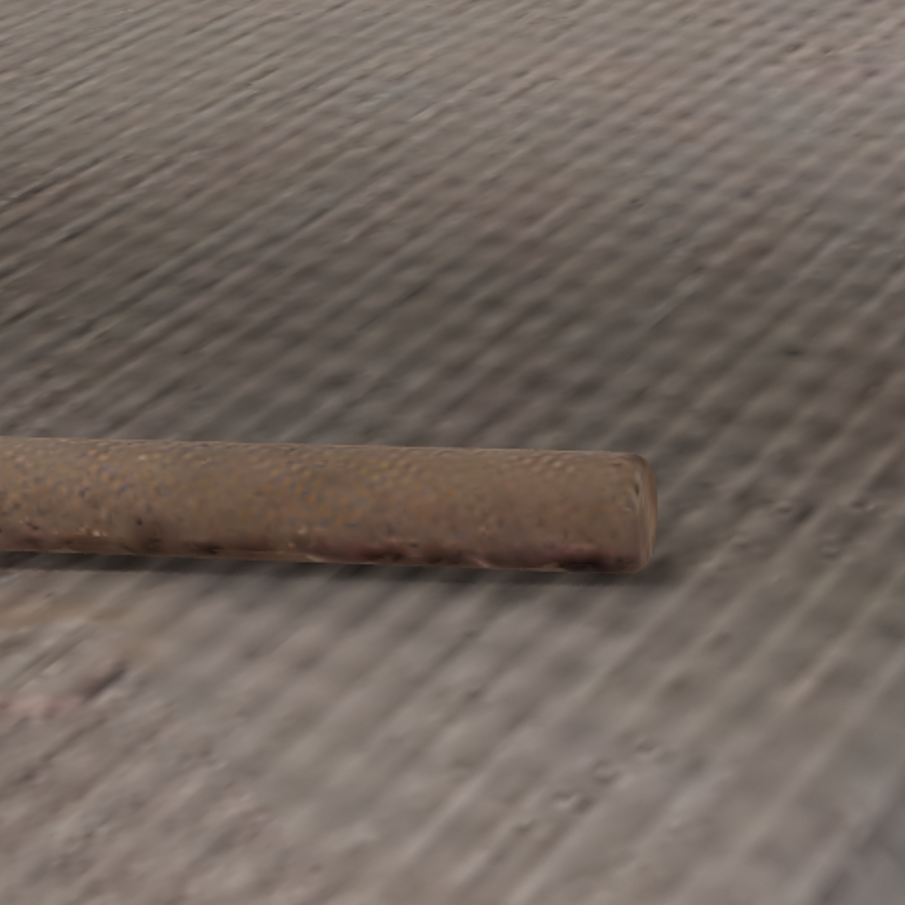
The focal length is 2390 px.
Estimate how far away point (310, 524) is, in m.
0.31
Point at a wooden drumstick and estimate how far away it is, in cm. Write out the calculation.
Location: (481, 518)
Edges: (300, 562), (303, 445)
Size in pixels = sqrt((303 - 300)^2 + (562 - 445)^2) = 117 px
Real size ≈ 1.5 cm
Distance = focal length * real size / size in pixels = 2390 * 1.5 / 117 = 30.6 cm
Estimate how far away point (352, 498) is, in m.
0.31
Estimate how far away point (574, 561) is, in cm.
30.2
